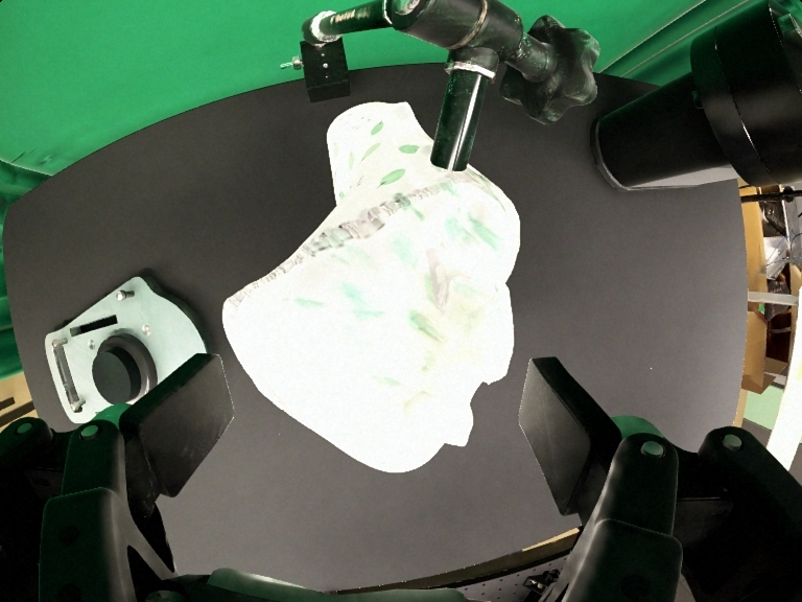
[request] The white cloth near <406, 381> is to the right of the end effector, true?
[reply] yes
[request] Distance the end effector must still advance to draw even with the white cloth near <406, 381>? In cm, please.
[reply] Something like 3.9 centimetres.
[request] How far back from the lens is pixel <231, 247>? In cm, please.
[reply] Pixel <231, 247> sits about 33.1 centimetres away.
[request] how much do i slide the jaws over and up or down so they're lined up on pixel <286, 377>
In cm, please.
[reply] Shift 4.8 centimetres to the left and 3.1 centimetres down.
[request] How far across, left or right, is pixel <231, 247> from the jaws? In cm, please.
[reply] Around 17.1 centimetres to the left.
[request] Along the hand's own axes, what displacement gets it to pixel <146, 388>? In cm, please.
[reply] The fingertips will meet pixel <146, 388> after a gripper-frame move of 26.8 centimetres to the left, 12.3 centimetres down and 16.6 centimetres forward.
